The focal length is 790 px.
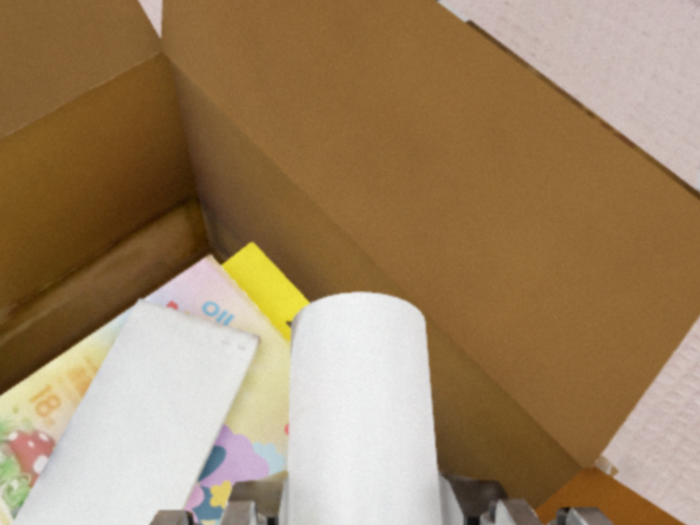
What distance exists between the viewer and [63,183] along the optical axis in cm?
43.2

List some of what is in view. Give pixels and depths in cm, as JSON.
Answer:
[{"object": "white rectangular slab", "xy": [181, 364], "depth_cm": 37.4}]

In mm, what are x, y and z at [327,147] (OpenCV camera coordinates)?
(-10, -49, 337)

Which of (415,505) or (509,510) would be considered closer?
(509,510)

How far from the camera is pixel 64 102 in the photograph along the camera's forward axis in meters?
0.389

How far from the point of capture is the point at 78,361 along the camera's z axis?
38.3cm

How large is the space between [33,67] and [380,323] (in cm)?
25.0

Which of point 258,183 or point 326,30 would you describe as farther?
point 258,183

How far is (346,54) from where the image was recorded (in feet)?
1.005

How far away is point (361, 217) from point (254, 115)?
76mm

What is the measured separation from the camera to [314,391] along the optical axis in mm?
218

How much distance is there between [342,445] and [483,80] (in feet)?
0.426

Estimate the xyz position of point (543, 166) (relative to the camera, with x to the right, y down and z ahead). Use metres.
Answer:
(0.062, -0.031, 0.257)

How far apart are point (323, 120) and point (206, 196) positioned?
0.195 meters

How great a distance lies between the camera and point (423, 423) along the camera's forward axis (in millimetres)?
217

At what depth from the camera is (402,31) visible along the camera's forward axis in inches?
11.05

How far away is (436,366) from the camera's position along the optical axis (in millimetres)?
368

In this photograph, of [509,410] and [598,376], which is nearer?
[598,376]
